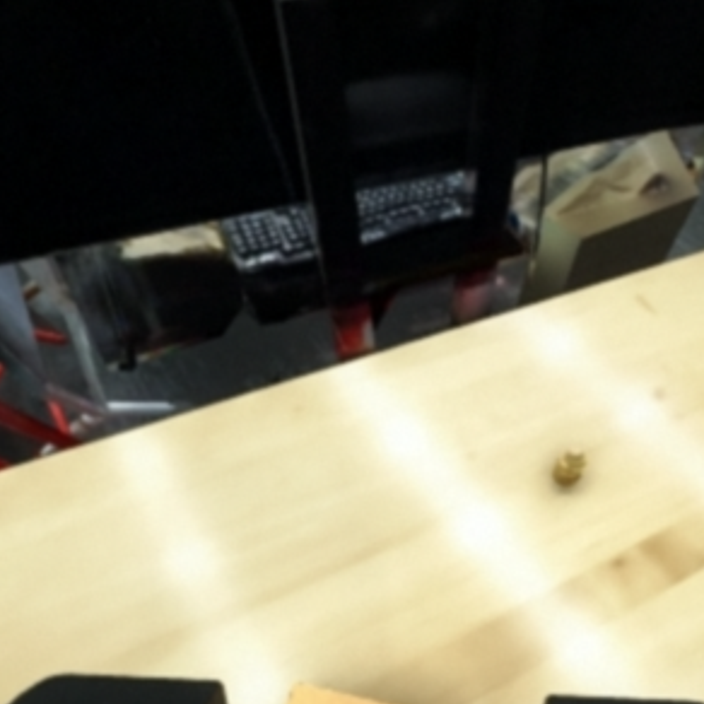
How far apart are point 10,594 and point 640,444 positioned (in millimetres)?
333

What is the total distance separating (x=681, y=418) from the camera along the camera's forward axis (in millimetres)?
248

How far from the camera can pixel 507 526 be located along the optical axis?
0.701 ft

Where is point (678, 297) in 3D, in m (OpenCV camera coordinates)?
(0.255, -0.036, 0.323)

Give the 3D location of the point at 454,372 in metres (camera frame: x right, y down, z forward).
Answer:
(0.072, 0.020, 0.292)

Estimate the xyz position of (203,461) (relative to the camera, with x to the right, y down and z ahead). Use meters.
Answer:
(-0.077, 0.068, 0.264)

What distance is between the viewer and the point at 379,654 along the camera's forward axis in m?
0.180

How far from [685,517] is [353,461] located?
0.186 meters

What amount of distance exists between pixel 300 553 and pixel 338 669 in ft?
0.189

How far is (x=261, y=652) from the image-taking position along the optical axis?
0.620 ft

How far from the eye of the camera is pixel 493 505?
22.3cm

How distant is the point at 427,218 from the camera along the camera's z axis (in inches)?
33.61

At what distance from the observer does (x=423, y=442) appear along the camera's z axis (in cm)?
25.7

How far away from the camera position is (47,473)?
26.9 cm

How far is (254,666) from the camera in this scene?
0.607 ft
